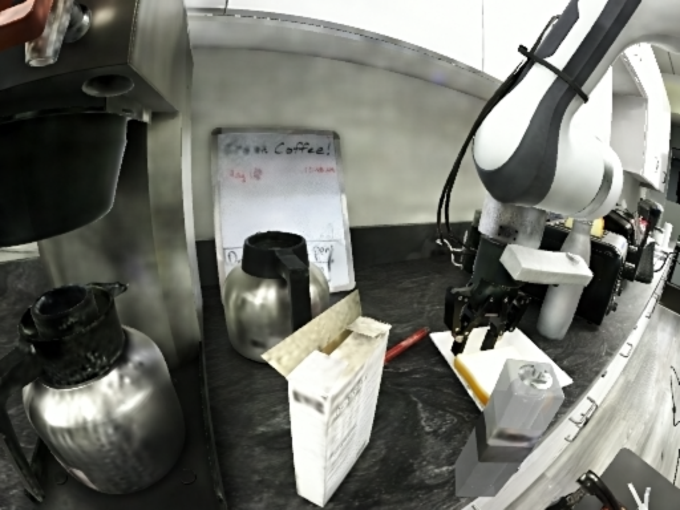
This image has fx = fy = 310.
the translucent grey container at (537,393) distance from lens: 17.3 cm
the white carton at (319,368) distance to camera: 18.3 cm
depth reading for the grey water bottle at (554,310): 46.7 cm
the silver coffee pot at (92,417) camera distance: 15.7 cm
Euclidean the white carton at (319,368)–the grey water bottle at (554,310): 49.8 cm
